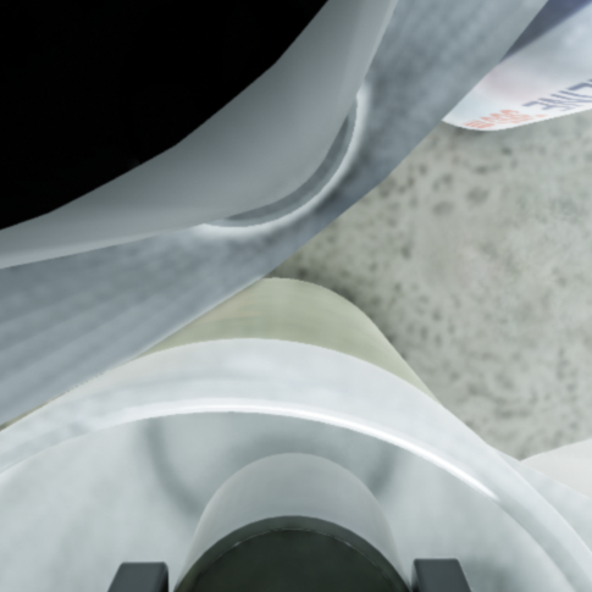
How far would I have to move to get from the spot at pixel (129, 31) to the spot at pixel (499, 534) in a straight line in cm? Just the number.
14.3
From the camera, how far is the spot at pixel (436, 488) in cm? Just the number.
12.6
What's the distance from my viewpoint to the spot at pixel (223, 11) in cm? Just the number.
14.5
From the camera, how far is the spot at pixel (129, 31) in cm? Just the number.
14.1
